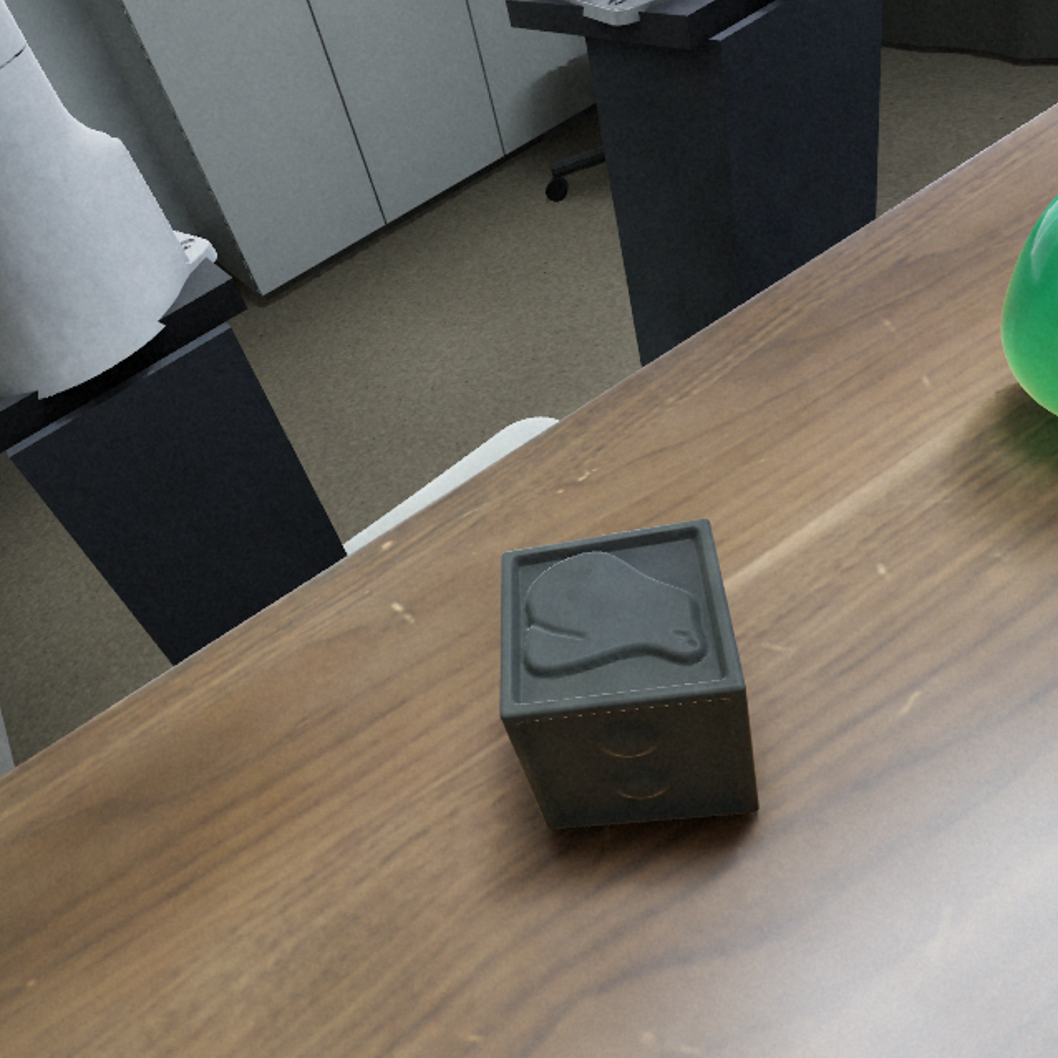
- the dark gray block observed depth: 210mm
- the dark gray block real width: 53mm
